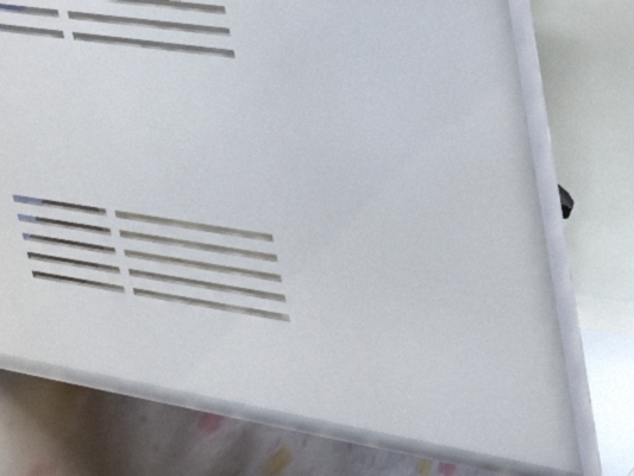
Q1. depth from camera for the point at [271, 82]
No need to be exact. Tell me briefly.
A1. The point at [271, 82] sits 0.56 m from the camera.

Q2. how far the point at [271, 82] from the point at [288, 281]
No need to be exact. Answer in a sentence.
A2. The 3D distance between the point at [271, 82] and the point at [288, 281] comes to 0.05 m.

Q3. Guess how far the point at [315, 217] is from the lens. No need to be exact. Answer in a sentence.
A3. The z-distance from the camera to the point at [315, 217] is 0.57 m.

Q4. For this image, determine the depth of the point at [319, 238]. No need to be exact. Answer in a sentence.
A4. The point at [319, 238] has a depth from the camera of 0.57 m.

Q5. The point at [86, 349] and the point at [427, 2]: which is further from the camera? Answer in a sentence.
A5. Between the point at [86, 349] and the point at [427, 2], the one lying at greater depth is the point at [86, 349].

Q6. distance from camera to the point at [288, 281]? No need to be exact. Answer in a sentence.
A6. Relative to the camera, the point at [288, 281] sits at a depth of 0.58 m.

